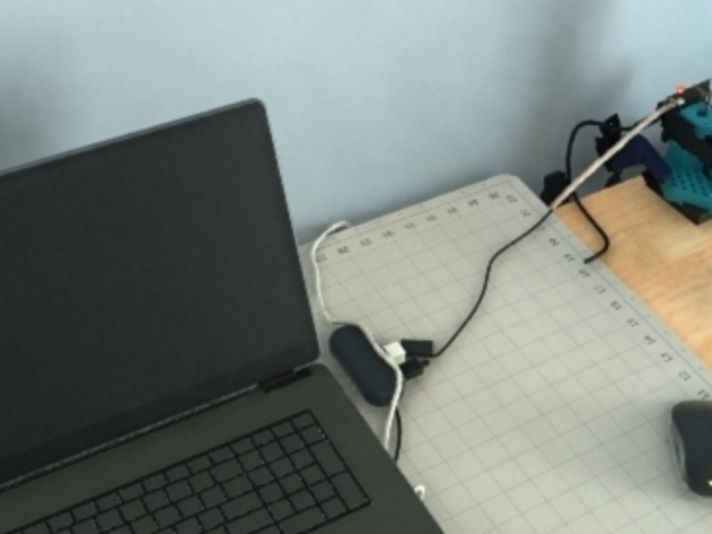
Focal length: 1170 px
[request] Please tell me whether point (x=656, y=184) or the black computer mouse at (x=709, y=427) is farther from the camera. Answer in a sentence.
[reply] Between point (x=656, y=184) and the black computer mouse at (x=709, y=427), the object deeper in the scene is point (x=656, y=184).
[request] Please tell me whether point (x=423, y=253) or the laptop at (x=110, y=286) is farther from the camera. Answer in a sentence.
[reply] Between point (x=423, y=253) and the laptop at (x=110, y=286), the object deeper in the scene is point (x=423, y=253).
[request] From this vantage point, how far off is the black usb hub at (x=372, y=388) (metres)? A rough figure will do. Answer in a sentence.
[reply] The photo places the black usb hub at (x=372, y=388) at a depth of 0.99 m.
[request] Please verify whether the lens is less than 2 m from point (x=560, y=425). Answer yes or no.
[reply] Yes
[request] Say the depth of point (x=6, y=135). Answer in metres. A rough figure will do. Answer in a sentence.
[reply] Point (x=6, y=135) has a depth from the camera of 0.94 m.
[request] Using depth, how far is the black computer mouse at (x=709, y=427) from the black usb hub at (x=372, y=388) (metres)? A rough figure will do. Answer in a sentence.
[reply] The estimated distance from the black usb hub at (x=372, y=388) to the black computer mouse at (x=709, y=427) is 0.28 m.
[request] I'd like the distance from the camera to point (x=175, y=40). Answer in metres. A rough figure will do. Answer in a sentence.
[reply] The z-distance from the camera to point (x=175, y=40) is 0.97 m.
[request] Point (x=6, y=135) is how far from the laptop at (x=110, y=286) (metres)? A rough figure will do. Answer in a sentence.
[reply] A straight line from the laptop at (x=110, y=286) to point (x=6, y=135) would be 0.16 m long.
